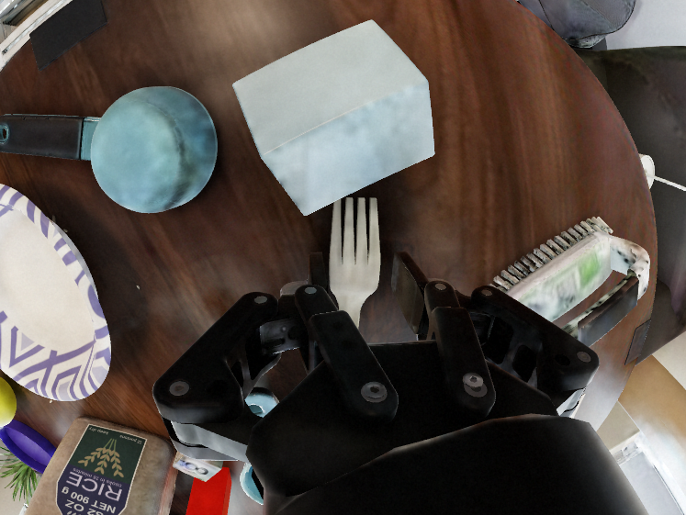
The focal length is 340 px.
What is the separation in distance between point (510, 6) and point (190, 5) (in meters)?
0.164

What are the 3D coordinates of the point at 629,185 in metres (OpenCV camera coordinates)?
(0.213, -0.055, 0.186)

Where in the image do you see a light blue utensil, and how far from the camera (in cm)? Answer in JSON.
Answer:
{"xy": [152, 135], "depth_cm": 11.2}

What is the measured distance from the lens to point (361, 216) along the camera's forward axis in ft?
0.547

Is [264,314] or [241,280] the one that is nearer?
[264,314]

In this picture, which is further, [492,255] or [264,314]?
[492,255]

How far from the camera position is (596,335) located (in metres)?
0.142

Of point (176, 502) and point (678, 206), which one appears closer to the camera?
point (176, 502)

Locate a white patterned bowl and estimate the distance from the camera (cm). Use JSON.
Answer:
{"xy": [20, 295], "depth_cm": 16.0}

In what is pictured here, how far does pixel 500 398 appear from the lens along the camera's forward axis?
78 millimetres

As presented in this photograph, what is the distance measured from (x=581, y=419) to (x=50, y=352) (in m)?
0.515

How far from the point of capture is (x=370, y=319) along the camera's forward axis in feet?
0.654

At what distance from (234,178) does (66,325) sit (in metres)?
0.158

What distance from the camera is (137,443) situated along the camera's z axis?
0.205m

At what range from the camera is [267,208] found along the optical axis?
0.544 feet

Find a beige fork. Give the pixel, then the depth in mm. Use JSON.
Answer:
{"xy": [354, 291], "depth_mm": 175}

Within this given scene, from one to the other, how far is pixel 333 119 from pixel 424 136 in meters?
0.033

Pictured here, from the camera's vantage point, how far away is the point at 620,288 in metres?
0.139

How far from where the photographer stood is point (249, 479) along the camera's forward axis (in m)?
0.187

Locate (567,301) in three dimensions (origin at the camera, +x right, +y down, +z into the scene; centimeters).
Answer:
(13.9, 2.5, 17.7)
